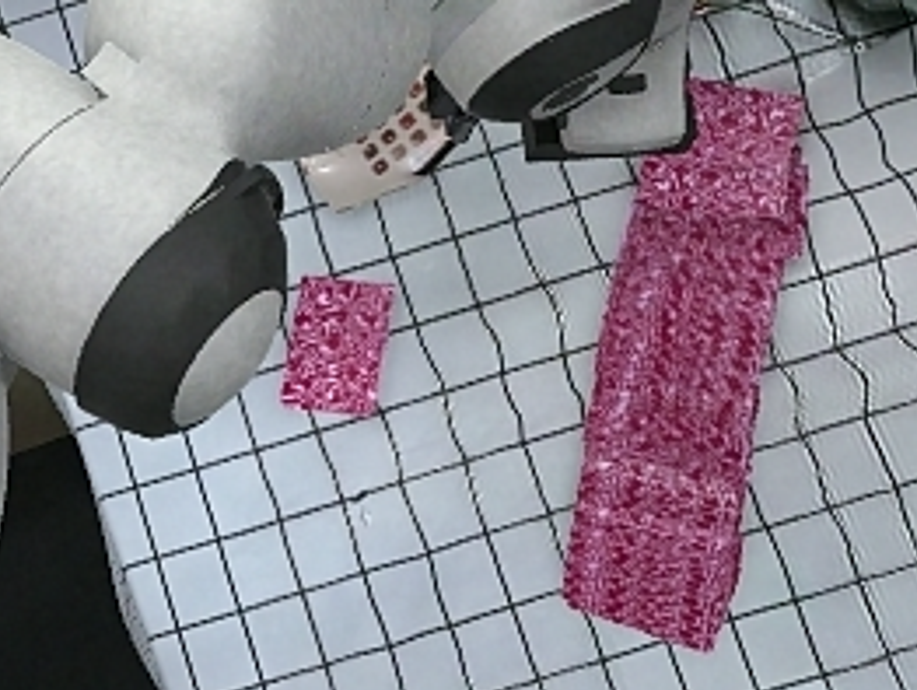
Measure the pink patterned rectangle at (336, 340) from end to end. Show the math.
Physical size ≈ 8.7 cm
Opposite edges: (325, 413), (347, 280)
Apparent size = sqrt((347 - 325)^2 + (413 - 280)^2) = 135 px
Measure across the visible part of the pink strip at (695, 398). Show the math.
Physical size ≈ 9.8 cm
Opposite edges: (595, 379), (758, 410)
Apparent size = sqrt((758 - 595)^2 + (410 - 379)^2) = 166 px
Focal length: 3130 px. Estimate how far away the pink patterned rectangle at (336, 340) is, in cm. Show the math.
Depth = focal length * physical size / apparent size = 3130 * 8.7 / 135 = 201.7 cm
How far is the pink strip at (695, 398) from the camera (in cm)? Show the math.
Depth = focal length * physical size / apparent size = 3130 * 9.8 / 166 = 184.8 cm
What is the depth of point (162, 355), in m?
1.223
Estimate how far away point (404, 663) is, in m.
1.826
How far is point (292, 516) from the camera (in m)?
1.867
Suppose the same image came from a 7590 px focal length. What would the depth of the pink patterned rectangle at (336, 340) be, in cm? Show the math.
Depth = focal length * physical size / apparent size = 7590 * 8.7 / 135 = 489.1 cm
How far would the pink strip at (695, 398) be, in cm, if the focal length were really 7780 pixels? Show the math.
Depth = focal length * physical size / apparent size = 7780 * 9.8 / 166 = 459.3 cm
